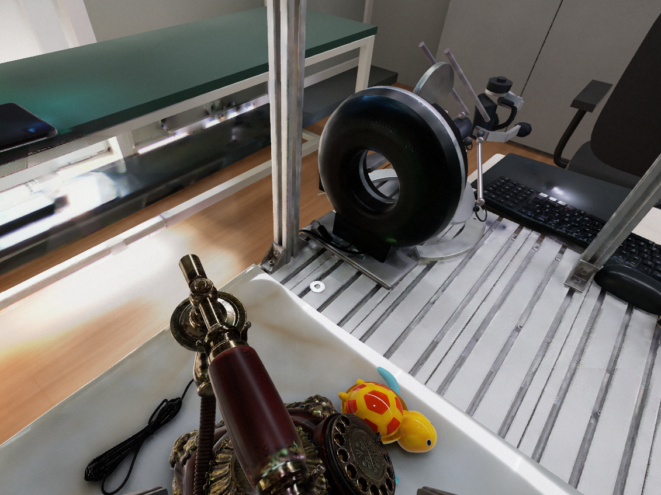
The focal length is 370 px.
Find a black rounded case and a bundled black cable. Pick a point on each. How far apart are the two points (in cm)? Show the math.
Black rounded case: pixel (629, 281), depth ~ 58.2 cm
Bundled black cable: pixel (116, 453), depth ~ 40.2 cm
Gap across the image ~ 73.4 cm
Depth gap = 58.2 - 40.2 = 18.0 cm
Total distance = sqrt(gap across the image**2 + depth gap**2) = sqrt(73.4**2 + 18.0**2) = 75.6 cm
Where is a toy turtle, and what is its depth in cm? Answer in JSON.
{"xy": [420, 435], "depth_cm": 40.0}
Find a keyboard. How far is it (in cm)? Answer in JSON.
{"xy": [572, 224], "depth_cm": 70.2}
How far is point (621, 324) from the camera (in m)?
0.575
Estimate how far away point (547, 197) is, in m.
0.777
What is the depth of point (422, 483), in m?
0.405
